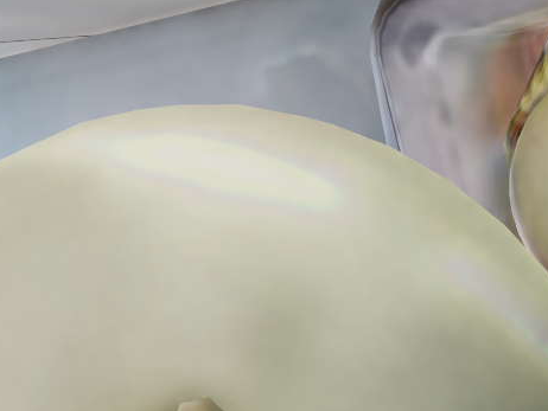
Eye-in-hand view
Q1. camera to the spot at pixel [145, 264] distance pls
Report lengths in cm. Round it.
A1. 8 cm

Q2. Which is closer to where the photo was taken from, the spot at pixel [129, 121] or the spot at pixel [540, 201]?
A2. the spot at pixel [129, 121]

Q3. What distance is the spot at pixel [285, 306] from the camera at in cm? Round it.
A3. 8 cm

